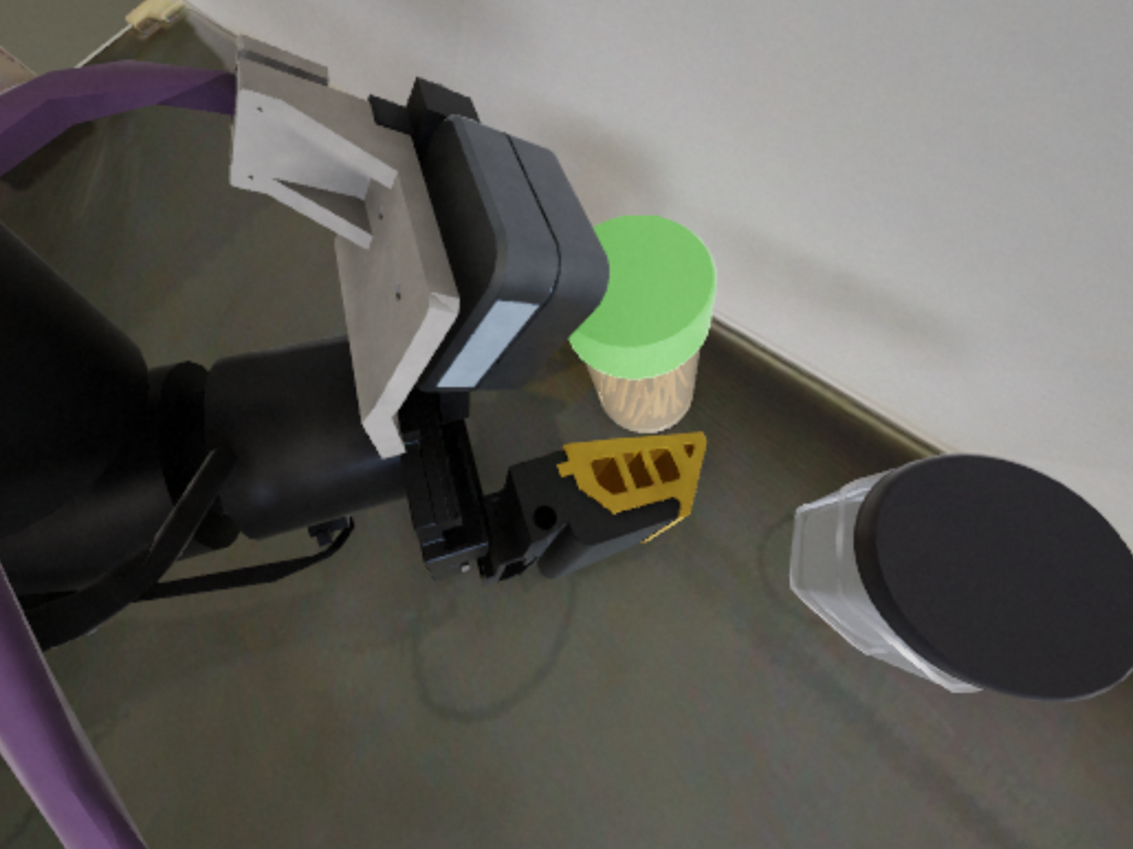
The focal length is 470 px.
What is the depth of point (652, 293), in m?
0.129
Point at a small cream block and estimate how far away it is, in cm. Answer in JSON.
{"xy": [155, 14], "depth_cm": 49.6}
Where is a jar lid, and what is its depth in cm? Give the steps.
Pixel: (1072, 599)
Edges: (948, 672), (1058, 480)
Span in pixels = √((1058 − 948)² + (672 − 480)²) = 221 px
Physical span ≈ 4.9 cm
Distance = focal length × physical span ÷ span in pixels = 470 × 4.9 ÷ 221 = 10.4 cm
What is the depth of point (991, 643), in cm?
9.6
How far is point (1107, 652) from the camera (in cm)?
9.2
